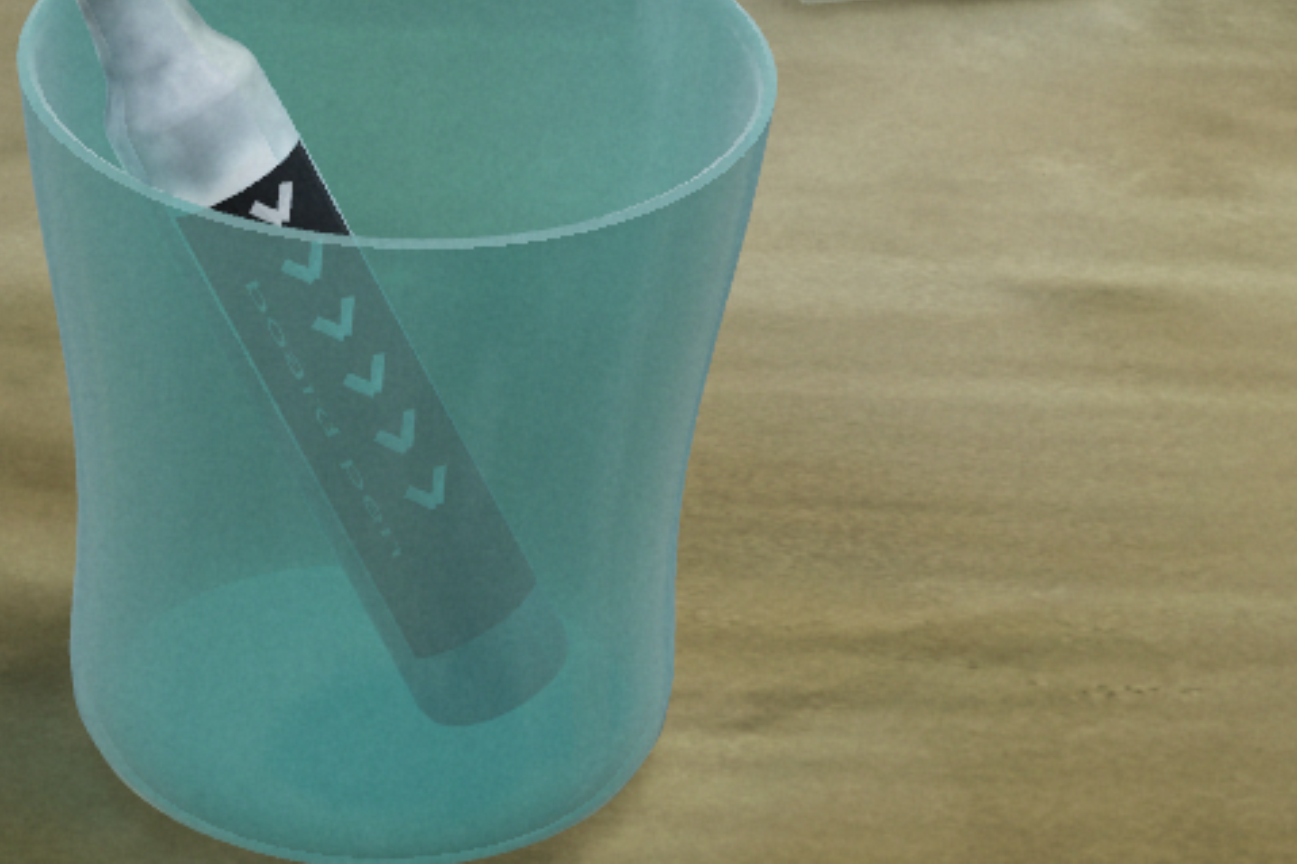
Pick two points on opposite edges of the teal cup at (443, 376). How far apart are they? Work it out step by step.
Real size ~ 6.4 cm
Opposite edges: (67, 376), (706, 376)
Apparent size = 706 - 67 = 639 px
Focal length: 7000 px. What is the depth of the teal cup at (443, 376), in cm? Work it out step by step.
Distance from the camera = focal length * real size / apparent size = 7000 * 6.4 / 639 = 70.1 cm
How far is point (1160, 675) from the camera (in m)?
0.759
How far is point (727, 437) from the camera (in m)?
0.799
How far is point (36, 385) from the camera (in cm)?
80.2
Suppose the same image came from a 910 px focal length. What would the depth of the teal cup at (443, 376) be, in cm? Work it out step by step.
Distance from the camera = focal length * real size / apparent size = 910 * 6.4 / 639 = 9.1 cm
